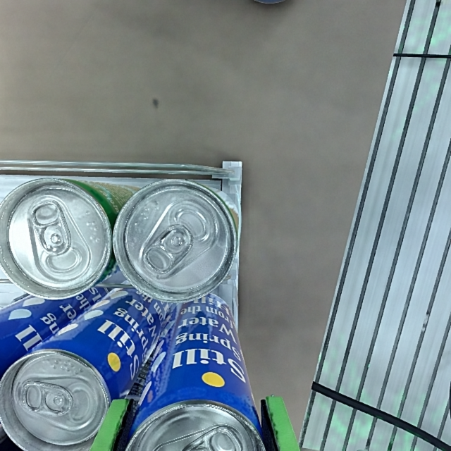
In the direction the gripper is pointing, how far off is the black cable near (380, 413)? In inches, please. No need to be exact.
8 inches
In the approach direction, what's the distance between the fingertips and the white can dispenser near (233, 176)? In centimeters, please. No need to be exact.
9 centimeters
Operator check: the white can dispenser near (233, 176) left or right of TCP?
Right
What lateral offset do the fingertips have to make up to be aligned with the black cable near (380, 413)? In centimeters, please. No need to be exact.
Right 21 centimeters
